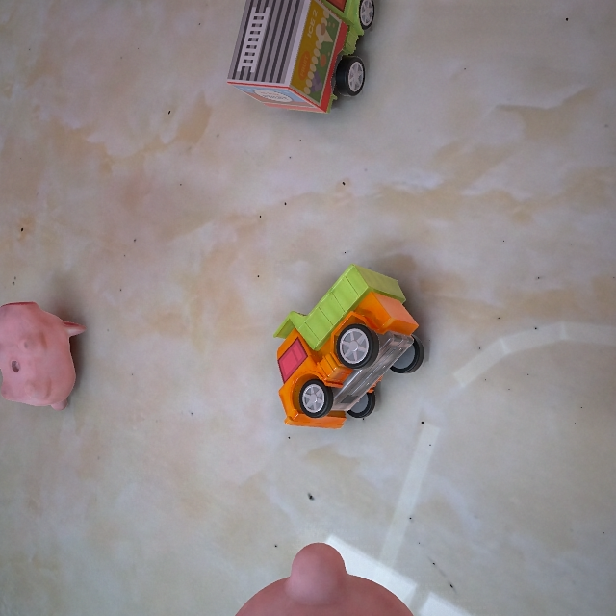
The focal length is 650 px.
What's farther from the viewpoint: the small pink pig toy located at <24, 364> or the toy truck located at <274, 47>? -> The small pink pig toy.
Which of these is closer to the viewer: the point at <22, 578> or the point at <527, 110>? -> The point at <527, 110>.
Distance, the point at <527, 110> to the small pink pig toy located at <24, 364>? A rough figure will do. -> Roughly 0.22 m.
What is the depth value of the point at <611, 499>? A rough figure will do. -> Roughly 0.18 m.
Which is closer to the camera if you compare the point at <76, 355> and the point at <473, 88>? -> The point at <473, 88>.
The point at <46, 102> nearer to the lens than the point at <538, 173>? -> No.
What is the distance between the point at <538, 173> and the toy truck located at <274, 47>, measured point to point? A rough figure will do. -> Roughly 0.09 m.
